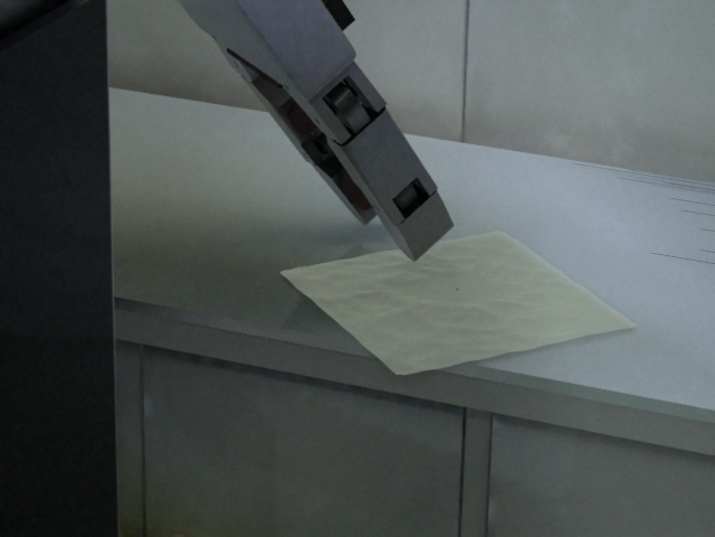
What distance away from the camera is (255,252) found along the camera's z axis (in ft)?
5.018

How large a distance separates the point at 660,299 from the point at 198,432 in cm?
30.1

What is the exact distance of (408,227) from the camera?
146.3 centimetres

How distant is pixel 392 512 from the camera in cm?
148.8

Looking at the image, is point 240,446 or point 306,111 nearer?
point 306,111

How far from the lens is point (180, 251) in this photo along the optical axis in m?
1.529

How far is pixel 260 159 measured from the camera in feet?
5.504

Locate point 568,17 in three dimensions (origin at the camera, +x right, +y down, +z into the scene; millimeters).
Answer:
(146, -174, 1671)

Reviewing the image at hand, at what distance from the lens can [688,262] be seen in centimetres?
152.9

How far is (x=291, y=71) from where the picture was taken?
1.354 m

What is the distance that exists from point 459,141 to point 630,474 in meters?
0.396

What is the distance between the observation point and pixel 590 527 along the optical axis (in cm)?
143.6

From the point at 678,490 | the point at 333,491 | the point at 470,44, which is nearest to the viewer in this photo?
the point at 678,490

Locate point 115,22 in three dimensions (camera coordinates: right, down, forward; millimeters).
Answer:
(-181, -183, 1803)

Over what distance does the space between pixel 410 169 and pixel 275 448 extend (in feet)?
0.656

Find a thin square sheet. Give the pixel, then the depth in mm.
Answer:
[413,328], 1428 mm

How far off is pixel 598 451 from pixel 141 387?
0.985 feet

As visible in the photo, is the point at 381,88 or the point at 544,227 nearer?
the point at 544,227
